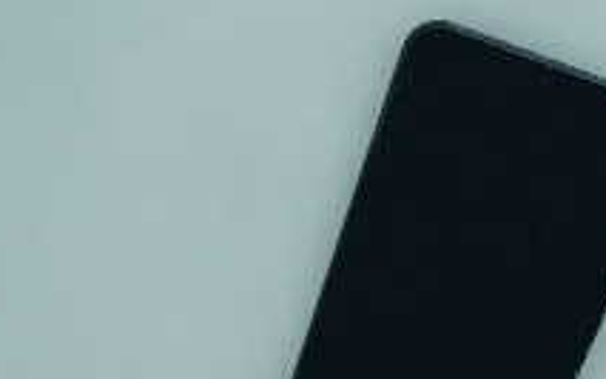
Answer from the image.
> the depth at the black phone @ 442,346?
A. 76 millimetres B. 235 millimetres C. 134 millimetres
B.
> Checking: how far is the point at 416,280 from my camera right now?
A. 149 millimetres B. 233 millimetres C. 96 millimetres
B.
> Compute the depth of the point at 357,346 in camera coordinates.
A. 114 millimetres B. 240 millimetres
B.
> Report the point-to-point distance between the point at 487,186 and the point at 357,346.
A. 125 millimetres B. 61 millimetres C. 29 millimetres
B.
> What's the distance from my viewpoint to the point at 465,314?
A. 501 millimetres B. 232 millimetres
B.
> I'd like the distance from the camera to the point at 487,186.
A. 405 millimetres B. 224 millimetres
B.
> depth from camera for the point at 556,263
A. 224 millimetres B. 330 millimetres C. 487 millimetres
A.
> Quick one: depth of the point at 522,294?
A. 697 millimetres B. 398 millimetres C. 227 millimetres
C.
